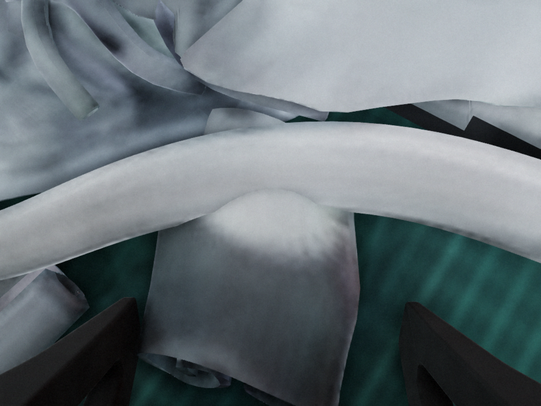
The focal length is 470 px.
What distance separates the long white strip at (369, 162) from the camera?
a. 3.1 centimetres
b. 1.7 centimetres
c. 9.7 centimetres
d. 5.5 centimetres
c. 9.7 centimetres
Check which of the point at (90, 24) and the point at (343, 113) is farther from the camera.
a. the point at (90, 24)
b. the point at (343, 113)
b. the point at (343, 113)
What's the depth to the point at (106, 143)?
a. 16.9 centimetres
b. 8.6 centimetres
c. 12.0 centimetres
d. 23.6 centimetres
c. 12.0 centimetres
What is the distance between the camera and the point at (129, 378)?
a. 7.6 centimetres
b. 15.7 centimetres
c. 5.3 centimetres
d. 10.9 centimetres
d. 10.9 centimetres
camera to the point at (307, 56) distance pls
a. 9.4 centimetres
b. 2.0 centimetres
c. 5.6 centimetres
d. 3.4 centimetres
a. 9.4 centimetres
